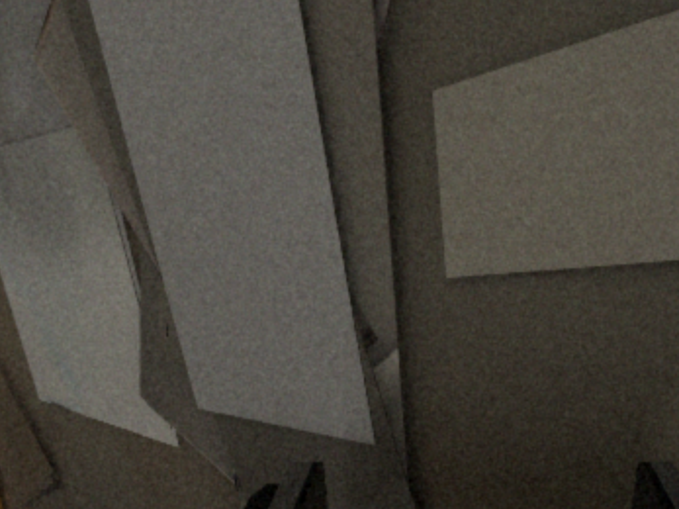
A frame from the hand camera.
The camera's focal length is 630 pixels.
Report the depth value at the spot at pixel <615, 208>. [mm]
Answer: 188
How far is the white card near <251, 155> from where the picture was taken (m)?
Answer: 0.285
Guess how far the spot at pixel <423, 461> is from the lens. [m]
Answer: 0.270
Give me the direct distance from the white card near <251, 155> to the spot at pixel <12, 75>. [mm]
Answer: 231
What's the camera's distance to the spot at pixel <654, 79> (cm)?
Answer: 17.4
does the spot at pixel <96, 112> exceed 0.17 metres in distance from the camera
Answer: Yes
